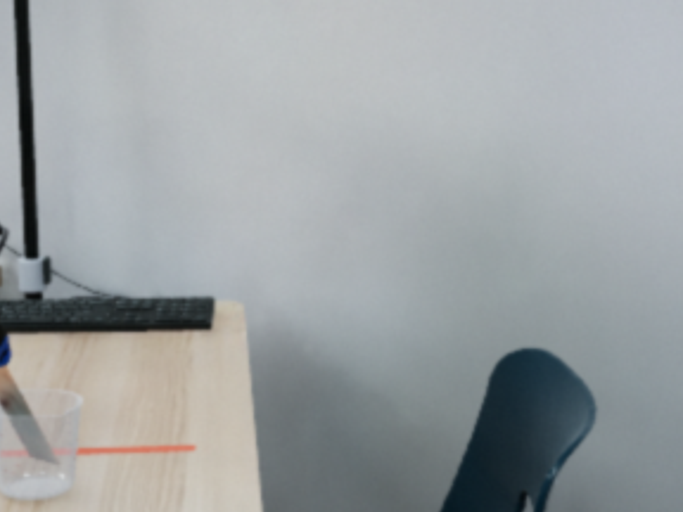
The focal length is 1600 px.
Guess how far the pole mount at (36, 273) is from the lens. [feet] Leave out the unit.
Answer: 8.0
Tell me the distance from the viewpoint to the point at (451, 112). [feet] Leave out the unit.
Answer: 6.8
Tell me how far into the scene the clear empty measuring cup at (34, 458) sits, measured from the camera. [feet] Leave out the unit.
Answer: 5.0
please estimate depth for the black keyboard at (62, 316)
[feet] Leave out the unit.
Answer: 7.2
Please tell me the depth of the chair at (532, 453) as seen from the camera. [feet] Leave out the unit.
Answer: 5.5
